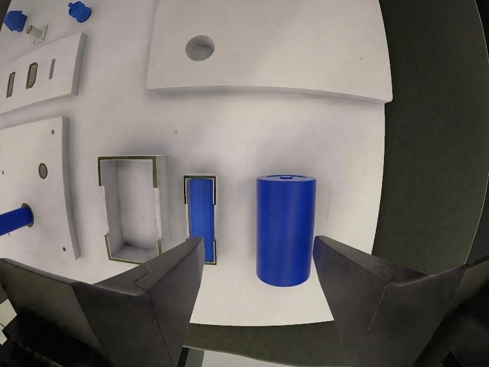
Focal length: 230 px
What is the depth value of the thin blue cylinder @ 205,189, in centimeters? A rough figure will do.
Approx. 12cm
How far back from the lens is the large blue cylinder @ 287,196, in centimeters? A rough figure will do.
Approx. 11cm
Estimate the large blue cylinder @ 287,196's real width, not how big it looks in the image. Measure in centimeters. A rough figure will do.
Approx. 3cm
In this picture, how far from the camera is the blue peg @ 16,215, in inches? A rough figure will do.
Approx. 5in
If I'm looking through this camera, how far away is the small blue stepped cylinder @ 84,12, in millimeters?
Approx. 111mm
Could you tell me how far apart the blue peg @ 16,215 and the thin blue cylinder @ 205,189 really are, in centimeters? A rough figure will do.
Approx. 16cm
